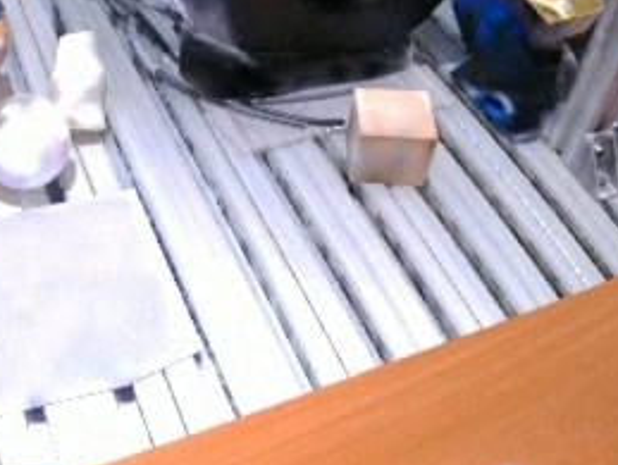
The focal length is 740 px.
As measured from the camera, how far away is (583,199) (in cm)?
50.7

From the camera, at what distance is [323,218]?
1.465ft

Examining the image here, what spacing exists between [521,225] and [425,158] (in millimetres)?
78

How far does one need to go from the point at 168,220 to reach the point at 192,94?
116mm

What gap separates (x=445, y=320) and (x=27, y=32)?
0.375m

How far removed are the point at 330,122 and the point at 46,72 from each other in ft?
0.670

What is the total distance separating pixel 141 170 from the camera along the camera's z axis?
1.470 feet

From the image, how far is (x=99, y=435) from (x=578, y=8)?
523 mm

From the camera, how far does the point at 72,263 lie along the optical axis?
38.8cm

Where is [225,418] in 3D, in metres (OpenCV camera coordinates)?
(-0.040, 0.092, 0.360)

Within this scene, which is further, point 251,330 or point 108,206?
point 108,206

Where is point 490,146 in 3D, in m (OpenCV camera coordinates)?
(0.131, -0.062, 0.525)

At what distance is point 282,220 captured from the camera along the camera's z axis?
43.9 cm

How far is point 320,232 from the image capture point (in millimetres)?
438

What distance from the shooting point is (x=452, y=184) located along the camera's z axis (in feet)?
1.604

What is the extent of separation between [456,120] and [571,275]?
0.486 feet

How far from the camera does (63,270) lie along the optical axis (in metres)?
0.383

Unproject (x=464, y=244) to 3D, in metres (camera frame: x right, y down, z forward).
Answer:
(0.097, 0.006, 0.461)

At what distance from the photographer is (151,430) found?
1.095 feet
